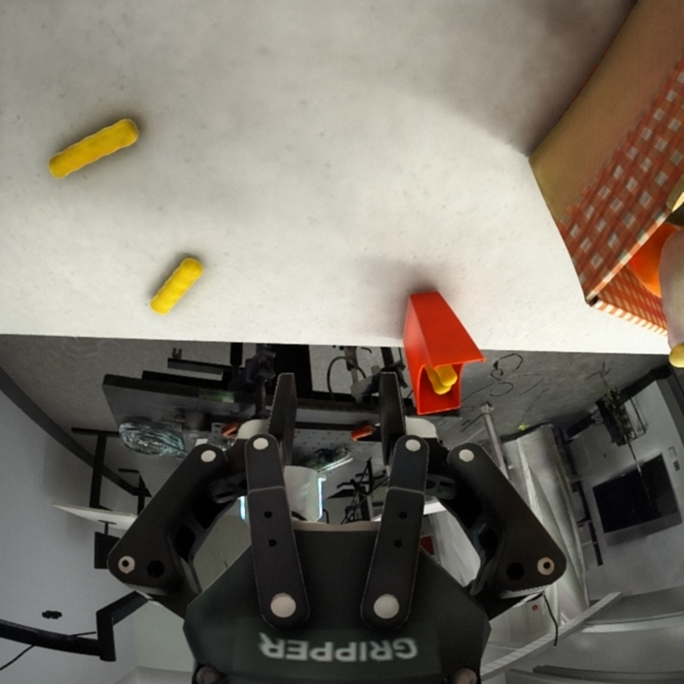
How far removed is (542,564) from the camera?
0.07m

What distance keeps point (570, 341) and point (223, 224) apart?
1.227 feet

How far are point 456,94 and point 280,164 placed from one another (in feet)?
0.31

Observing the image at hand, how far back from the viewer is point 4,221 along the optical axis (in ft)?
0.45

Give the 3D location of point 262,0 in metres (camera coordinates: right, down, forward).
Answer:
(-0.032, -0.136, 0.089)

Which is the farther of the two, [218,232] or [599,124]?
[218,232]

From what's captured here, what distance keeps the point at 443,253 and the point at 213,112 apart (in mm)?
162

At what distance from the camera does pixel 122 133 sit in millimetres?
115

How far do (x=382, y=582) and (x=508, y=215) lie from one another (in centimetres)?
21.2

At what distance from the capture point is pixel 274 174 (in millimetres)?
161

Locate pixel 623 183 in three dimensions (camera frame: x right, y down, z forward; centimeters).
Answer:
(11.0, -6.2, 9.5)

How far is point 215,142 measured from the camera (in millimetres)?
141

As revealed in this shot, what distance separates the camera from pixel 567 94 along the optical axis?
0.13 metres

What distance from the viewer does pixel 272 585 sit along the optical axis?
7.2 cm

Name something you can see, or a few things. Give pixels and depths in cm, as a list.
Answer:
- yellow toy fry (109, 142): 11.7 cm

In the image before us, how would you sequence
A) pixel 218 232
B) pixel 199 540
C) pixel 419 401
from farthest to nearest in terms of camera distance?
pixel 419 401 > pixel 218 232 > pixel 199 540

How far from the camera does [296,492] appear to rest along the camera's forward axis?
550 millimetres

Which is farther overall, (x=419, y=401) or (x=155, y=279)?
(x=419, y=401)
